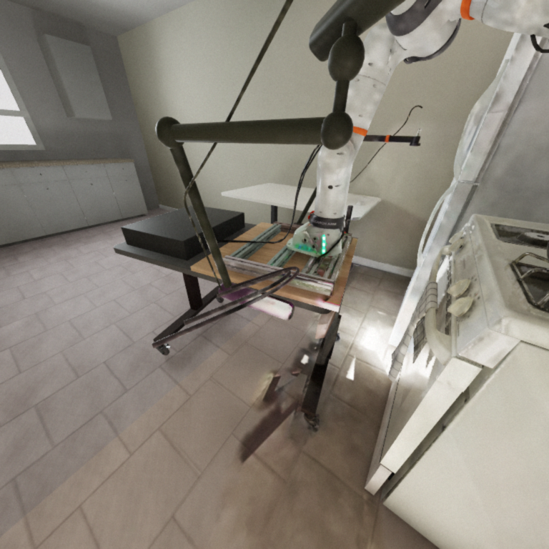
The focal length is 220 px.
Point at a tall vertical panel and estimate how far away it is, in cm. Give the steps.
Location: (502, 109)
Opposite edges: (477, 100), (510, 116)
Size in pixels = √((510 - 477)² + (116 - 100)²) = 37 px
Physical size ≈ 12.7 cm
Depth = focal length · physical size / size in pixels = 220 · 12.7 / 37 = 75.5 cm
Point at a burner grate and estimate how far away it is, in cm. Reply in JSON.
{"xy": [541, 302], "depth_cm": 37.7}
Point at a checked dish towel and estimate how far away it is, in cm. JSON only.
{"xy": [432, 299], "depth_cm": 60.4}
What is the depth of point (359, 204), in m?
1.74
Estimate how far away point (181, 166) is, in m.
0.44
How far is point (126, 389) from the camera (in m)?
1.16
